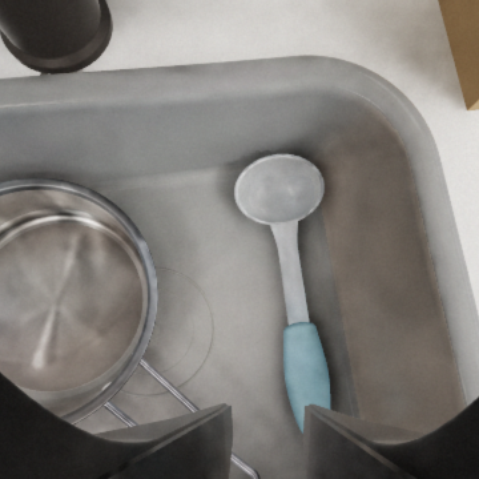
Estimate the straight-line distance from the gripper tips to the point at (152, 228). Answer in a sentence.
The gap from the gripper tips to the point at (152, 228) is around 11.9 cm.
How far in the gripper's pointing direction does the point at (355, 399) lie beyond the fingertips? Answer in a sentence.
The approach-axis offset between the TCP and the point at (355, 399) is 6.3 cm.
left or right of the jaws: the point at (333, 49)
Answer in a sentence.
The side of the gripper that the point at (333, 49) is on is the right.
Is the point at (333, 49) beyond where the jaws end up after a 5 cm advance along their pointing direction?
Yes.
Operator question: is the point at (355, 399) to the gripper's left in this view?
No.
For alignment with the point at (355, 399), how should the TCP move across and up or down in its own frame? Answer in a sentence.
It's 3.9 cm right and 5.7 cm down in the gripper's frame.
